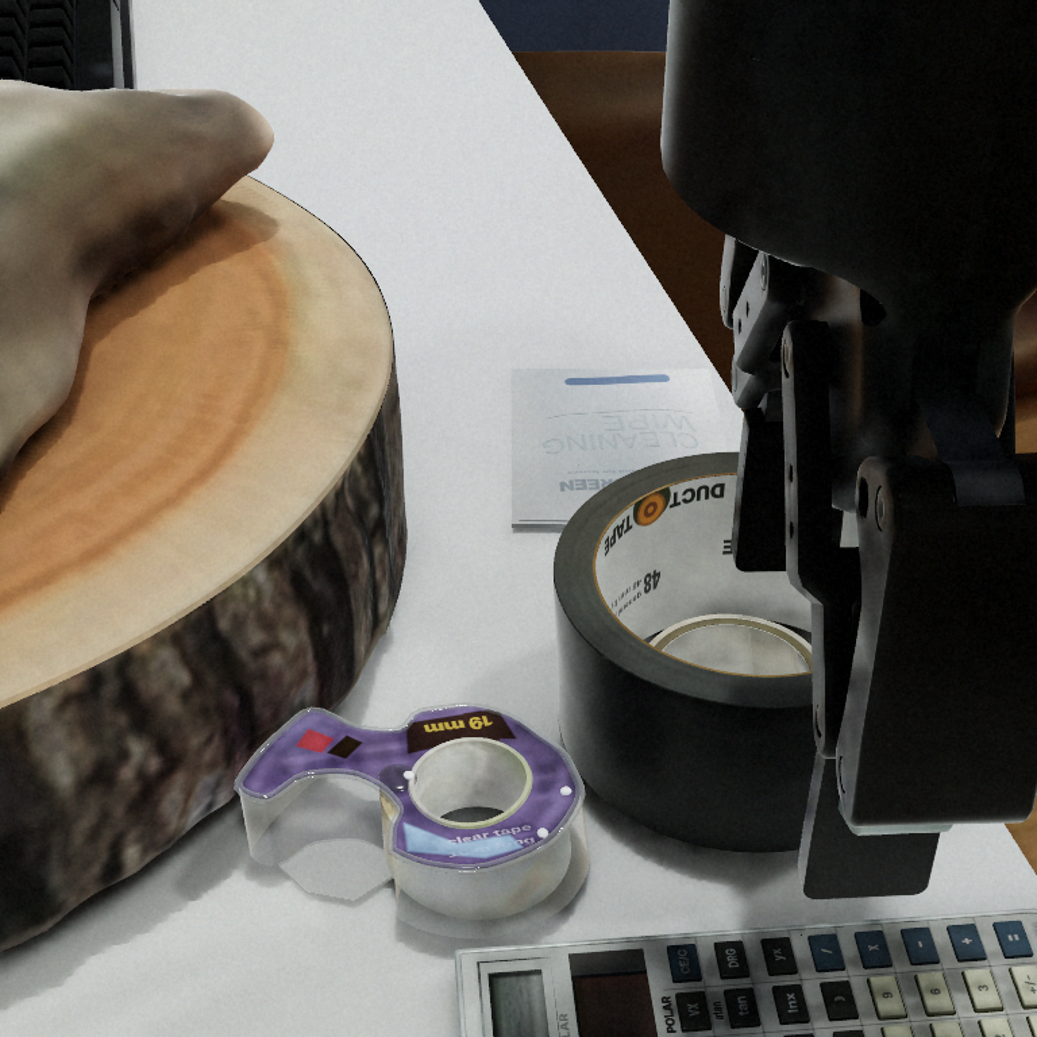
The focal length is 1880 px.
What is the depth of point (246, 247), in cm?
55.3
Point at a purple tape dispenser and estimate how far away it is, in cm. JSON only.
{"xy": [469, 876], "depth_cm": 41.9}
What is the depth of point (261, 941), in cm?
43.2
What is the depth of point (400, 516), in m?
0.532
